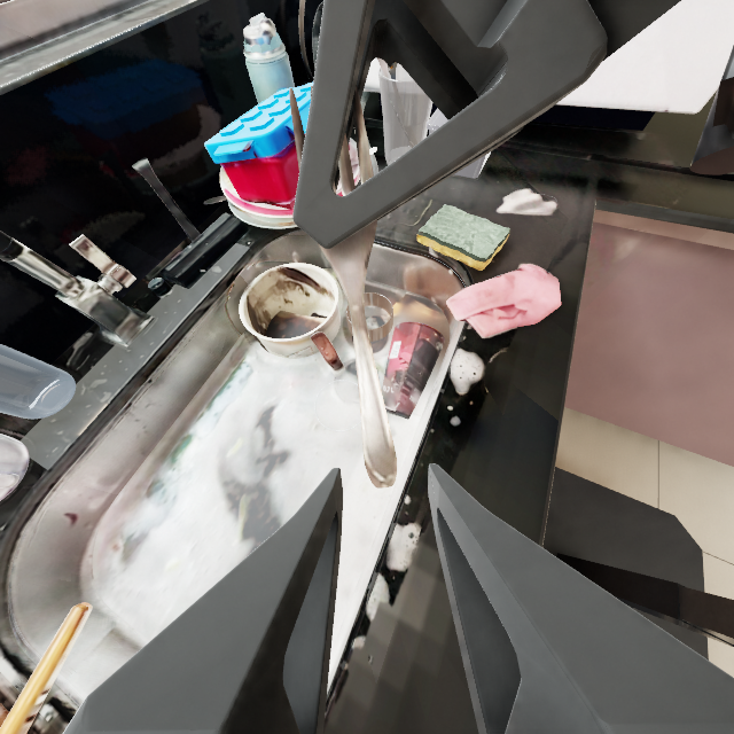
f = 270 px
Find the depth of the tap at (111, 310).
roughly 33.2 centimetres
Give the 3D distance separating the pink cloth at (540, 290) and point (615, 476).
roughly 114.0 centimetres
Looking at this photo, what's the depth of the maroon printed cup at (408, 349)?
roughly 41.5 centimetres
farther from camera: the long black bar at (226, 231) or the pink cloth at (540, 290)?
the long black bar
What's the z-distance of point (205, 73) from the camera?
roughly 39.2 centimetres
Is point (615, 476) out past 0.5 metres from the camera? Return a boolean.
true
